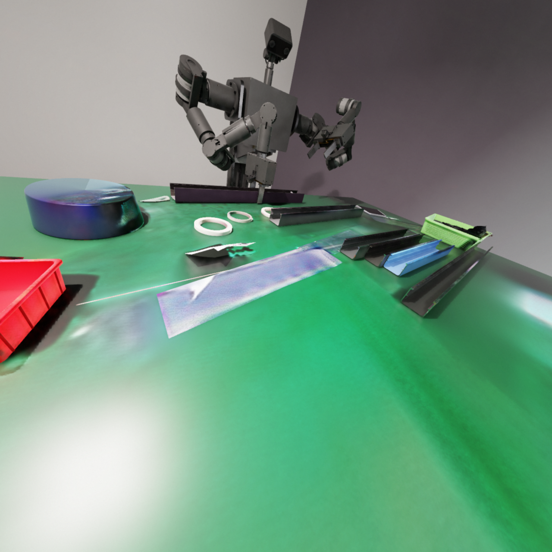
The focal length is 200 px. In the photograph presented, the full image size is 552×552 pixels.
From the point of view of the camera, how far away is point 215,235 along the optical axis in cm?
56.2

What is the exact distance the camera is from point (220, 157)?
83.9 cm

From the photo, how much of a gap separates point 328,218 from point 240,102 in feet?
2.184

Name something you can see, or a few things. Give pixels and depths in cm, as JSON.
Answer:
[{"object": "translucent plastic sheet", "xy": [206, 295], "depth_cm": 37.1}, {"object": "large dark cylinder", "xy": [119, 206], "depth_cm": 44.5}, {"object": "single black channel", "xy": [416, 297], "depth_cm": 52.8}, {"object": "long dark channel", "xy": [191, 193], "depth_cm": 69.9}]

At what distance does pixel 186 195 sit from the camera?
2.273ft

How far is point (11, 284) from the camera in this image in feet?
0.953

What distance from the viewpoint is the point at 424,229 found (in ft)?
3.563

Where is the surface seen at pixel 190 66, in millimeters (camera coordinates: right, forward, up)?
(-326, 763, 800)

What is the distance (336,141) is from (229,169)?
0.745 metres

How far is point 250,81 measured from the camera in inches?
34.79

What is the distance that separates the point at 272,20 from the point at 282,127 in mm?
362

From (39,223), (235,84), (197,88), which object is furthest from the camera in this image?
(235,84)

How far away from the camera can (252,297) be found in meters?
0.393

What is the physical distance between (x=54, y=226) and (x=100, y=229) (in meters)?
0.072

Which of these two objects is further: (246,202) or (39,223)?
(246,202)

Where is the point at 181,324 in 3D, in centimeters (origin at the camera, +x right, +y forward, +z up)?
(-14.7, 31.1, -7.5)

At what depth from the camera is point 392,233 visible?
0.838 meters

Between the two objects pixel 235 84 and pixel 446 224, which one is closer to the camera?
pixel 235 84
